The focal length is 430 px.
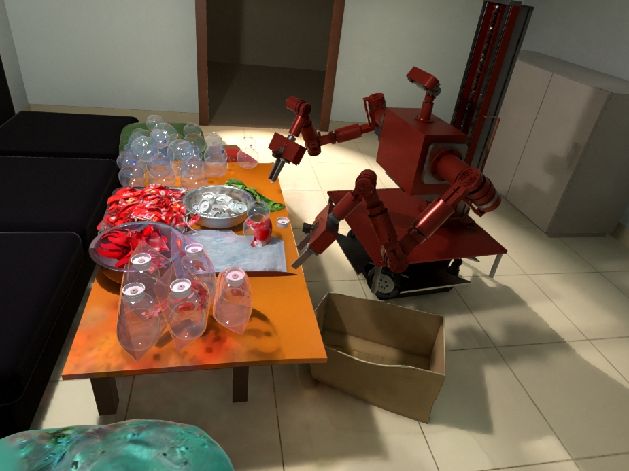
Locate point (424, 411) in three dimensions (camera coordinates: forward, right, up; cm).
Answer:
(127.4, 32.8, -52.3)

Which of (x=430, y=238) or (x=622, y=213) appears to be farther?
(x=622, y=213)

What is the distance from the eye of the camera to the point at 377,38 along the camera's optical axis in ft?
10.23

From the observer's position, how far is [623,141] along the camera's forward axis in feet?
6.74

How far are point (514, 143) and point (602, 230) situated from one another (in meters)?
0.69

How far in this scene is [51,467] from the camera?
0.84m

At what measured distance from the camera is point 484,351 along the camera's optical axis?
1565 mm

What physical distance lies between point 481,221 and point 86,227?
1.98 meters

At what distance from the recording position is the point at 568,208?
2.23 metres

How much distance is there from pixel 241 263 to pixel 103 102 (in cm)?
233.9

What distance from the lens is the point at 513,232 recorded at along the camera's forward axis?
7.737 feet

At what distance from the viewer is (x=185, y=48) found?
2.94 meters

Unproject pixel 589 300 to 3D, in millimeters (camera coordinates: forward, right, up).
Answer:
(1895, 1233, -292)

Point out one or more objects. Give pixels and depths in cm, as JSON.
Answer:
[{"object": "clear bottle", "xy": [179, 155], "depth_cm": 166.4}, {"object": "bagged bottle", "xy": [232, 301], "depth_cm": 103.0}, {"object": "wrapped bottle", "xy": [182, 296], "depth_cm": 99.6}, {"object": "cardboard box", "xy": [385, 362], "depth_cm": 146.9}, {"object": "red strap", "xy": [178, 206], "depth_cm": 150.5}]

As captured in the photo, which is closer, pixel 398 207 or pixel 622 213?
pixel 398 207

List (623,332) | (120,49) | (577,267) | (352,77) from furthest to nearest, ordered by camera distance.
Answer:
(352,77) > (120,49) > (577,267) > (623,332)

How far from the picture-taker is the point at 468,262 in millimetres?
2055

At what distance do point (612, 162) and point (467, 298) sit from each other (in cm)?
109.7
